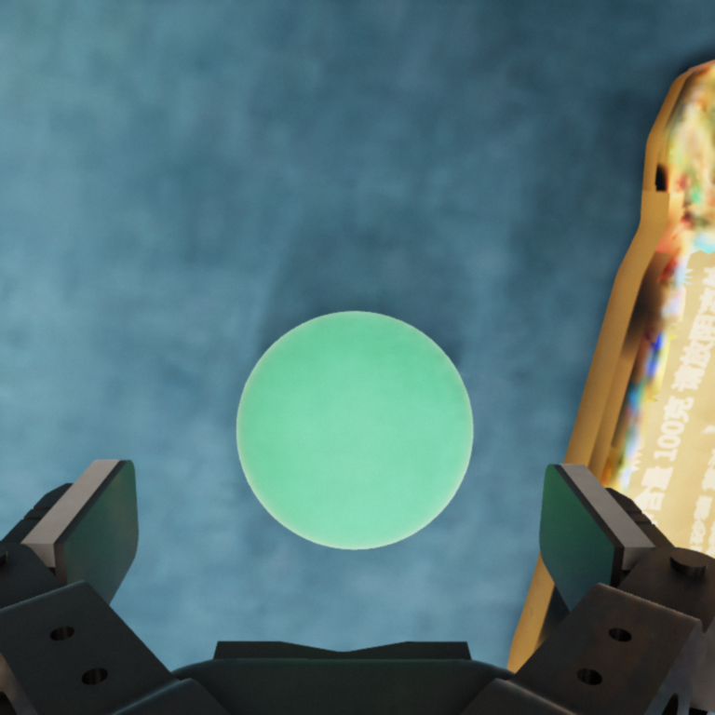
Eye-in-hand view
How much distance separates the camera from pixel (42, 531)? (in inches) About 4.4 inches
How much distance separates the camera from pixel (316, 478)? (in inches) About 6.3 inches
How much distance separates the camera from the green ball at (337, 409)? (in inches) About 6.3 inches
How much distance separates the camera from pixel (701, 264)? (in inches) About 7.3 inches
How much distance separates the camera from pixel (652, 636)? (in inches) About 3.1 inches
How much distance separates the camera from pixel (711, 686)? (in inches) About 3.9 inches
How far is pixel (158, 702) from me, looking through this camera? (in inches) About 2.5 inches
How far away does pixel (657, 535) sit from the point where this was shot? (in inches) About 4.8 inches
